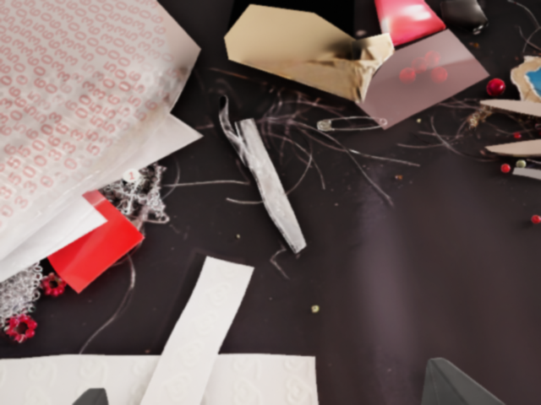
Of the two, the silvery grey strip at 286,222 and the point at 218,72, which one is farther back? the point at 218,72
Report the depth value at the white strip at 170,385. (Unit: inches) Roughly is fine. 9 inches
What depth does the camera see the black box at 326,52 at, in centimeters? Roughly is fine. 31 centimeters
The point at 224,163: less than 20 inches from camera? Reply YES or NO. YES
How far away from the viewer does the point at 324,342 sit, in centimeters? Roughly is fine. 26 centimeters
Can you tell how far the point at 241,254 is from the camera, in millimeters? 277 millimeters
